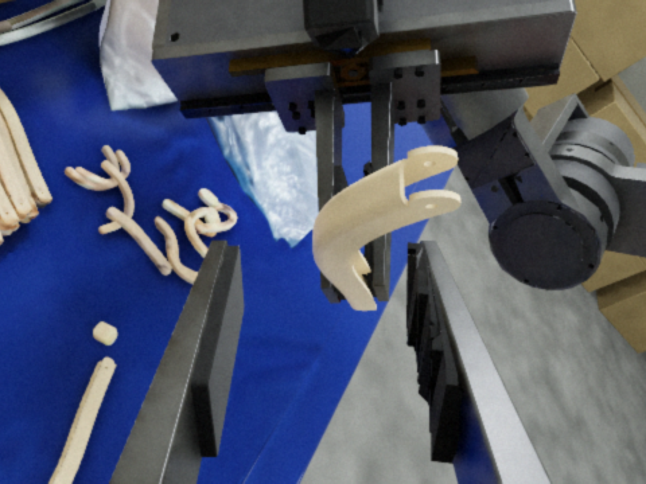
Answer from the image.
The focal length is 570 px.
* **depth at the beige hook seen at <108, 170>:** 17.3 inches.
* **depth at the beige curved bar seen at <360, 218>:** 4.5 inches.
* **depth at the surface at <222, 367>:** 4.4 inches.
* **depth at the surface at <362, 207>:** 4.5 inches.
